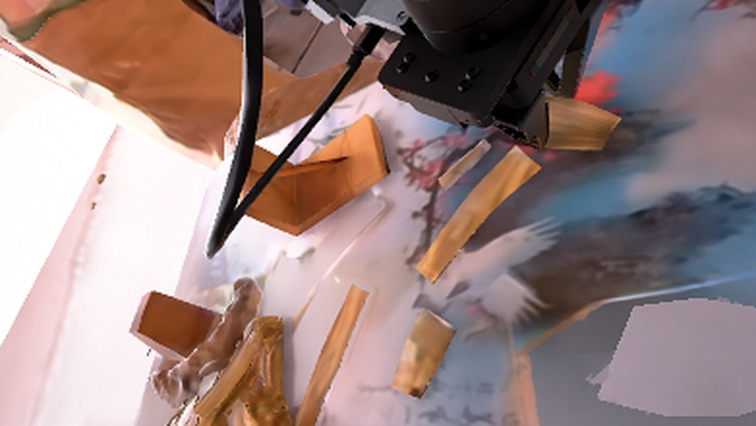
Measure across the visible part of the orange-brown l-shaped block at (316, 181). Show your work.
Physical size ~ 12.4 cm
Edges: (259, 221), (380, 138)
Size in pixels = sqrt((380 - 259)**2 + (221 - 138)**2) = 147 px
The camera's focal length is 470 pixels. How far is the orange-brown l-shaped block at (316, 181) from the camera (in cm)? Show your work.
Distance = focal length * physical size / size in pixels = 470 * 12.4 / 147 = 39.6 cm
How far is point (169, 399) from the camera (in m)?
0.45
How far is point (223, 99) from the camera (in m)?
1.09
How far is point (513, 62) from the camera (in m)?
0.19
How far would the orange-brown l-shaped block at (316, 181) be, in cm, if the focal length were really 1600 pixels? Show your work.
Distance = focal length * physical size / size in pixels = 1600 * 12.4 / 147 = 135.0 cm
